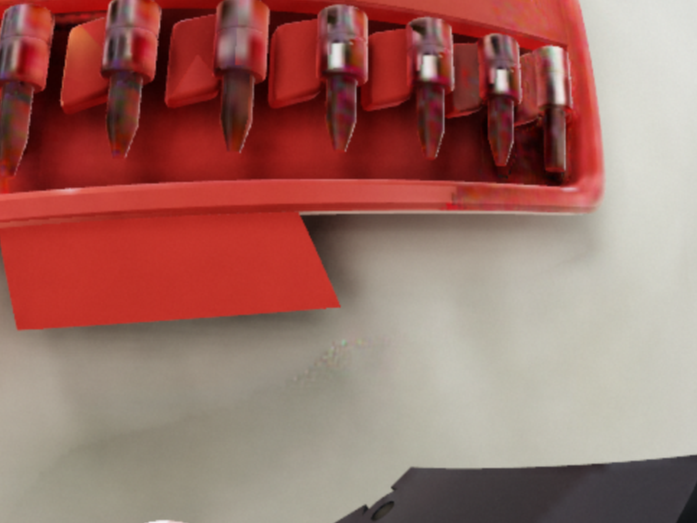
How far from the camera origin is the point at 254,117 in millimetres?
118

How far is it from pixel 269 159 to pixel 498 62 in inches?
2.66

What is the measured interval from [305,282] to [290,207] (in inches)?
0.64

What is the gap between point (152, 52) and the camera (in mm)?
98

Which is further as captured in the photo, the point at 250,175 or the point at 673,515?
the point at 250,175

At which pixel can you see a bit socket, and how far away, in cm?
(130, 61), 9.4 cm

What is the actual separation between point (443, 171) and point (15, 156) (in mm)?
104

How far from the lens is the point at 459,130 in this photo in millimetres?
139

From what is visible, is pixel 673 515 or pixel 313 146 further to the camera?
pixel 313 146

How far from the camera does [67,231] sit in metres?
0.09

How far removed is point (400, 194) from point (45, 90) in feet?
0.28

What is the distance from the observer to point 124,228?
97mm

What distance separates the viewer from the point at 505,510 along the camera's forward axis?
0.04 meters

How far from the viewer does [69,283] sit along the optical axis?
0.303 feet

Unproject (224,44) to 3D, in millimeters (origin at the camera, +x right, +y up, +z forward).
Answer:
(-25, 47, 103)

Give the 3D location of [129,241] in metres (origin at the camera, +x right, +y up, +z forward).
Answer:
(-0.044, 0.004, 0.097)

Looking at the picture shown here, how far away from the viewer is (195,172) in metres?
0.11

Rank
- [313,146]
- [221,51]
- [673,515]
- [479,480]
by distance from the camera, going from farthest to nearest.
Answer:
[313,146] > [221,51] > [479,480] > [673,515]
